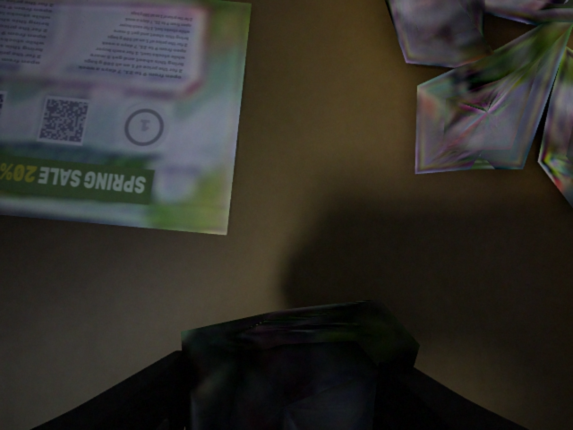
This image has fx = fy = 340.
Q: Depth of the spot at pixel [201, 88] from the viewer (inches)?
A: It's 5.7 inches away.
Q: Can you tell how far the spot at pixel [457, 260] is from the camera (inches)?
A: Depth: 5.5 inches.
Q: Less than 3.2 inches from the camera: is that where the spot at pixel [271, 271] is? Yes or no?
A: No.
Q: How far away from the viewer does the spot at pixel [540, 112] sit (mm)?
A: 127 millimeters.
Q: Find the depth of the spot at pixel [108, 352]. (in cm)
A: It's 13.6 centimeters away.
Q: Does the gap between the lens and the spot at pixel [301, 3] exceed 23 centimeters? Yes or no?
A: No.
